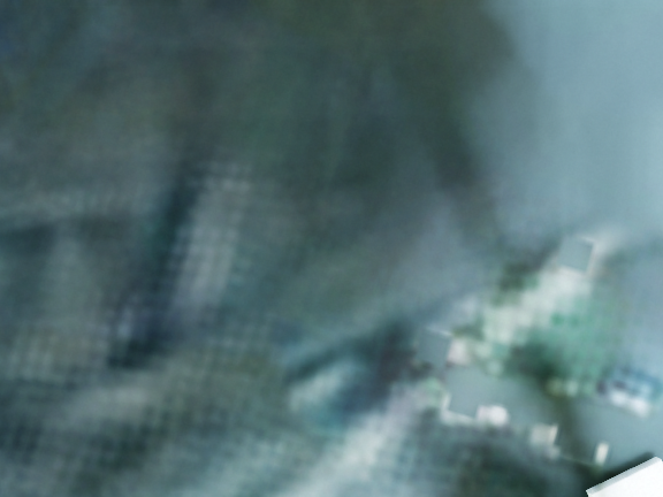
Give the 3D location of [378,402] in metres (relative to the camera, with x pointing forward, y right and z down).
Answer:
(0.164, 0.007, 0.024)

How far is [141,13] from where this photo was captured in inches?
6.57

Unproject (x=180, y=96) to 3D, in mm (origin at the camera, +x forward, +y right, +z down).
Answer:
(166, -24, -24)

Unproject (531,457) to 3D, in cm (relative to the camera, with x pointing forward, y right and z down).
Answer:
(16.3, 3.1, 3.2)

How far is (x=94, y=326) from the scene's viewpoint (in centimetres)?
16.5

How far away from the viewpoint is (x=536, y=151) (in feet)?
0.543

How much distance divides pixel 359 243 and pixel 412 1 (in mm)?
39

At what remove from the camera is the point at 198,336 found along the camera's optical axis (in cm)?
16.4

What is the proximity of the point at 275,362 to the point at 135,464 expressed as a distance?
2.6 centimetres

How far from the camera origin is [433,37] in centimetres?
16.7

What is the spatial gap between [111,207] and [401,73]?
5.0cm

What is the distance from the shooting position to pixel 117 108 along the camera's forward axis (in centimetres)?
16.6

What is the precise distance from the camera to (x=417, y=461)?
0.164 m

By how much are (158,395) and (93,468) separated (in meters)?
0.015

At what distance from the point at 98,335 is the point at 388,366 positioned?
0.045 meters

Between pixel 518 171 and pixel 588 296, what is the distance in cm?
2.2

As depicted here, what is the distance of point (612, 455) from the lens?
0.163 meters

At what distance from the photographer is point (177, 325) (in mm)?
165
